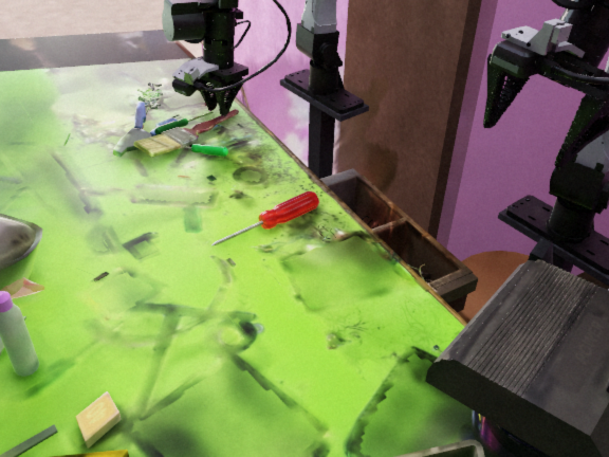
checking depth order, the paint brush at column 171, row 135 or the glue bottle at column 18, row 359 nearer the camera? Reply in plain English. It's the glue bottle.
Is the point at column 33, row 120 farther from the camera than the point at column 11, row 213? yes
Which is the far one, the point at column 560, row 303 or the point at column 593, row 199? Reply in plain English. The point at column 593, row 199 is more distant.
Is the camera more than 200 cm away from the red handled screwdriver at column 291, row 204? no
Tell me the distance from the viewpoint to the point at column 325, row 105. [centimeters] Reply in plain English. Depth: 136.9 cm.
